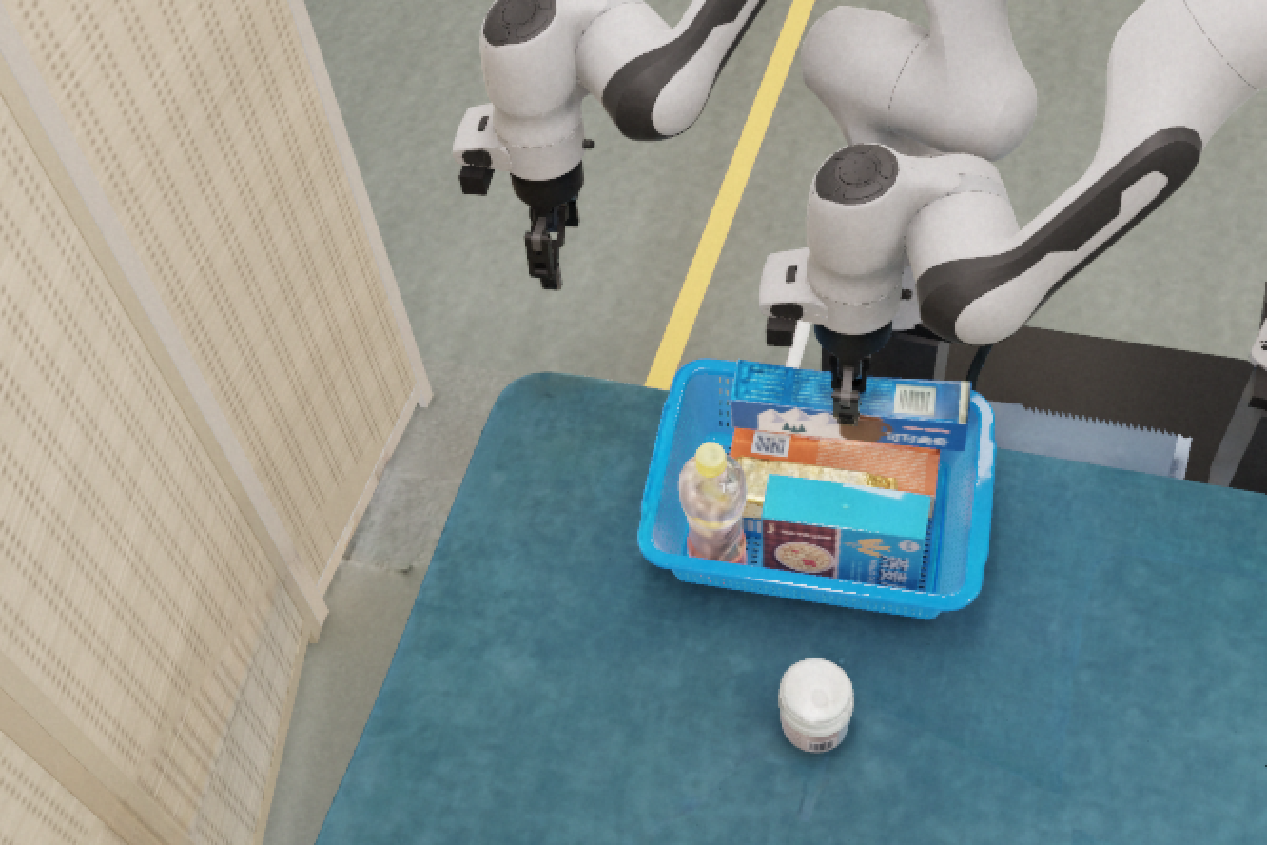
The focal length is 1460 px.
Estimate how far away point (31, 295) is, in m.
1.537
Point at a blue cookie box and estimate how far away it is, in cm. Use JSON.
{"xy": [786, 391], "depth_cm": 153.0}
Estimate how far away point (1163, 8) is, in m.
1.136
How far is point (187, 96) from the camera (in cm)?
179.2
